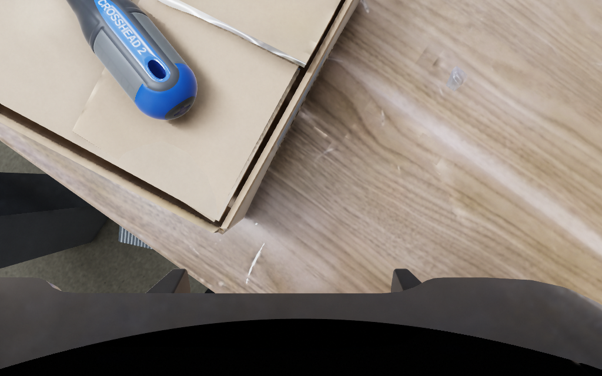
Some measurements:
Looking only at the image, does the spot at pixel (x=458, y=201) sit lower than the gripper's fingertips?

No.

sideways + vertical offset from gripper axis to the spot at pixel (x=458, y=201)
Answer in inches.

Aligning the claw with the spot at pixel (x=458, y=201) in the gripper frame takes 5.3 inches to the right and 3.5 inches down.

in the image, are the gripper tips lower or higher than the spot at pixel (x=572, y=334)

The gripper tips are higher in the image.

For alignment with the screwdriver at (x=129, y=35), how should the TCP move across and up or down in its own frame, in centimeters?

Move the gripper 8.0 centimeters to the left and 5.7 centimeters up.

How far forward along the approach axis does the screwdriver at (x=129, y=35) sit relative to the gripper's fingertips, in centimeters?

It's 10.9 centimeters.

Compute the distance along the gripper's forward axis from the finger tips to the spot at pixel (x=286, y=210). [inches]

It's 7.5 inches.

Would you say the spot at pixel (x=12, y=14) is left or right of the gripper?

Left, I think.

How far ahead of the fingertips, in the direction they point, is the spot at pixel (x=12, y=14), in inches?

5.9 inches more.

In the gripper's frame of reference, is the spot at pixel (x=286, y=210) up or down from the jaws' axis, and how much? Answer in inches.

In the tool frame, the vertical correction needed to align with the spot at pixel (x=286, y=210) is 3.7 inches down.

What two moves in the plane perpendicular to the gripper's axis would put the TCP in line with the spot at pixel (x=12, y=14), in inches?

In the gripper's frame, pointing the fingers straight at the spot at pixel (x=12, y=14) calls for a shift of 6.2 inches to the left and 2.4 inches up.

